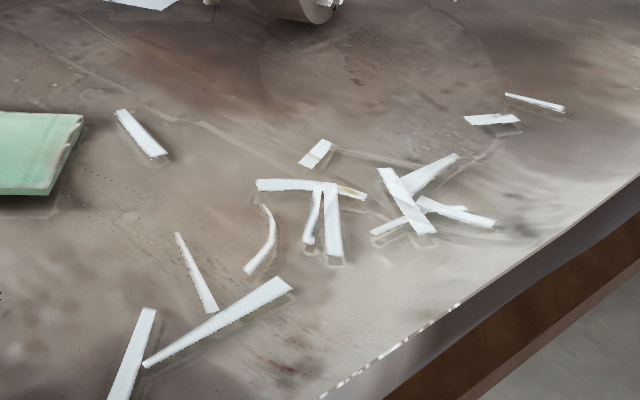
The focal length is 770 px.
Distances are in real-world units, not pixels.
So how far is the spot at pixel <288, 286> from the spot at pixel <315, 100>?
Approx. 8.8 cm.

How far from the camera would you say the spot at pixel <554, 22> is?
Approx. 29.8 cm.

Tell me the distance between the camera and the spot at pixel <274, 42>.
Approx. 26.8 cm.

